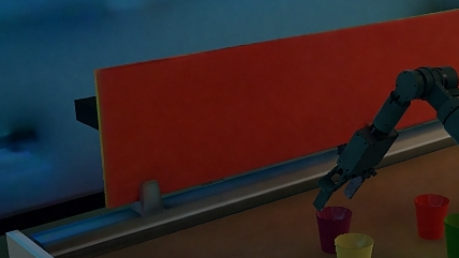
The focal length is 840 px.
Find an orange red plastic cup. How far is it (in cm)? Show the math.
Position in the image: (427, 227)
Endpoints: (431, 193), (431, 239)
Apparent size = 239 − 193 = 46 px
Actual size ≈ 10.6 cm
Depth = focal length × actual size / apparent size = 840 × 10.6 / 46 = 193.6 cm
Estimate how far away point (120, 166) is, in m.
1.818
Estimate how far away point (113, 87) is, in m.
1.758
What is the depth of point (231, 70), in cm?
194.4
